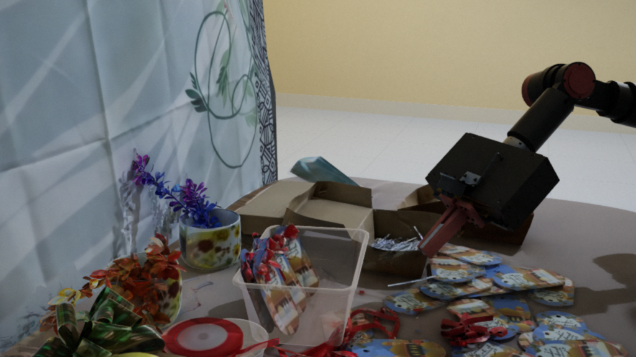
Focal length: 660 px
Q1. Check whether the distance from the camera to the orange artificial plant at 166,267 exceeds 40 cm.
A1. yep

Q2. Estimate, in the real 3D scene, the distance from the purple artificial plant at 189,201 to the clear plastic container at 323,245. Use cm.
A2. 21.2 cm

Q3. From this vantage point, how far off is the clear plastic container at 323,245 in cm?
A3. 87.9 cm

Q4. Checking: how far is the gift tag at 519,279 from my camera right now in cm?
A4. 90.8 cm

